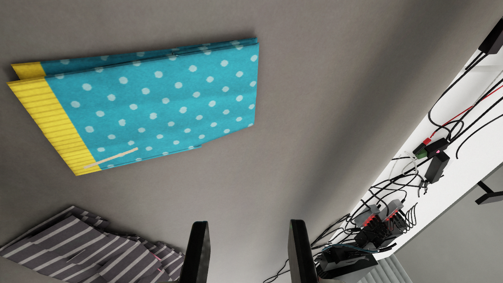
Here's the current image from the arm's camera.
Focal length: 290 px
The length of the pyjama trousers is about 0.248 m.
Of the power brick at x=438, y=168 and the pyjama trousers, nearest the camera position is the pyjama trousers.
